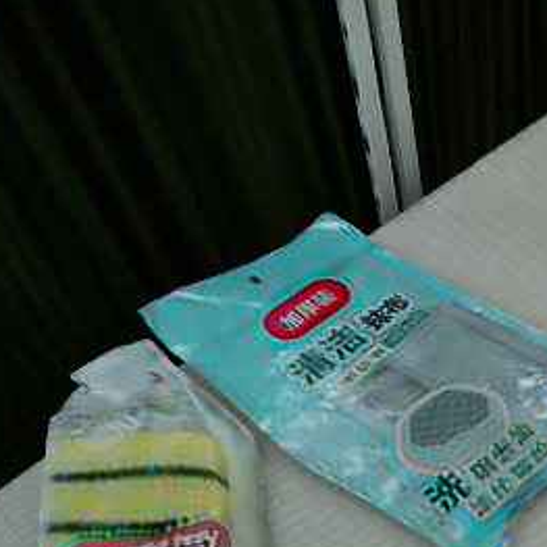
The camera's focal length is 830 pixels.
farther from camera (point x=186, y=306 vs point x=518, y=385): point x=186, y=306
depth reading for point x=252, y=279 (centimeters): 59.5
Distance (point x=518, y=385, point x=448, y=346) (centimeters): 5.3
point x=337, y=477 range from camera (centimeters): 47.9
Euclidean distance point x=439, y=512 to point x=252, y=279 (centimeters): 22.4
